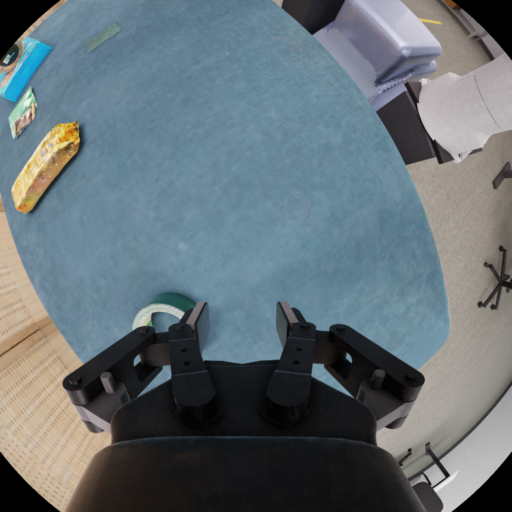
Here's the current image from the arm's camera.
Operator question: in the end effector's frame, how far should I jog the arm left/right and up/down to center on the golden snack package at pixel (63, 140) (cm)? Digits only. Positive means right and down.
-28.5, -20.8

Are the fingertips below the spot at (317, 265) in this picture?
yes

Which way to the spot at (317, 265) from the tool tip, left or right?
right

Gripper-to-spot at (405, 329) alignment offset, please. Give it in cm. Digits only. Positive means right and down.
30.2, 12.6

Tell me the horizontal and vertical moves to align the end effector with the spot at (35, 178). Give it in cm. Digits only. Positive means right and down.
-34.1, -15.4

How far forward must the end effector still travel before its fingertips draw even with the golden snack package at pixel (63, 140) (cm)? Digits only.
11.8

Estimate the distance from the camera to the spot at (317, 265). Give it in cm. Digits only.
30.9

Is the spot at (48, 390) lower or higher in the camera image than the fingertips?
lower

